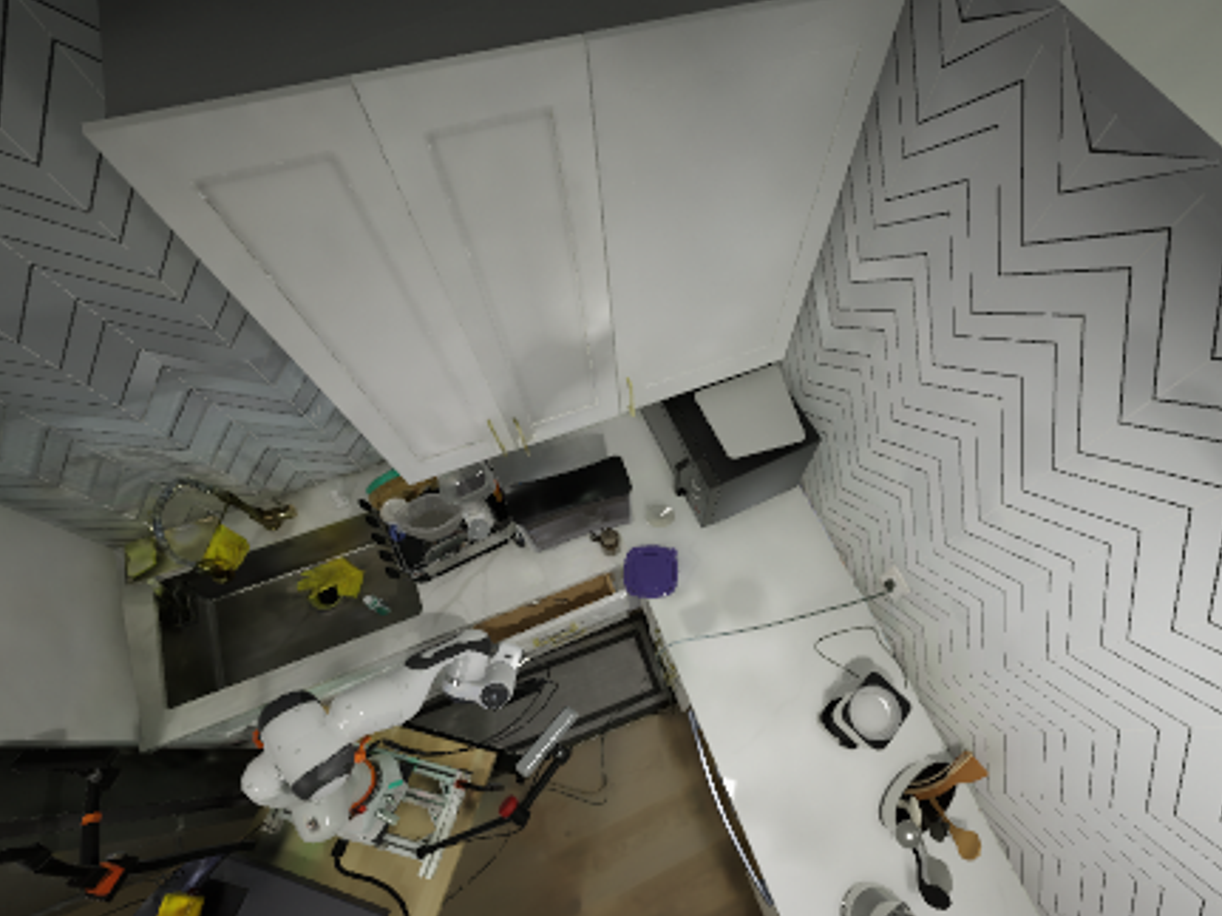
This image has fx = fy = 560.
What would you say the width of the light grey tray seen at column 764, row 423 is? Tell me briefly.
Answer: It's about 0.8 ft across.
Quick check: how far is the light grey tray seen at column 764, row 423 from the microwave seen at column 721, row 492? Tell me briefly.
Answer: The distance is about 0.8 ft.
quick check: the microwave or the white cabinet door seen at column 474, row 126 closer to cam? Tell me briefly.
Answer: The white cabinet door is nearer the lens.
